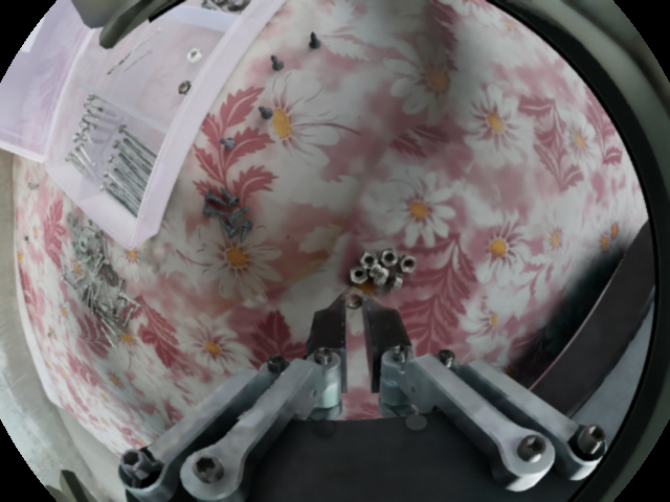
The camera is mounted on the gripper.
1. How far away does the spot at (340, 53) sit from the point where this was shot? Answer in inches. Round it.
roughly 5 inches
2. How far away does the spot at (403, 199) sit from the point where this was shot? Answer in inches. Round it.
roughly 6 inches
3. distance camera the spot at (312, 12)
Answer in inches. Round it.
roughly 5 inches
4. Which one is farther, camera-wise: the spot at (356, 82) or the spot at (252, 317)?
the spot at (252, 317)
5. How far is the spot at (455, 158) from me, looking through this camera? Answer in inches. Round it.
roughly 6 inches
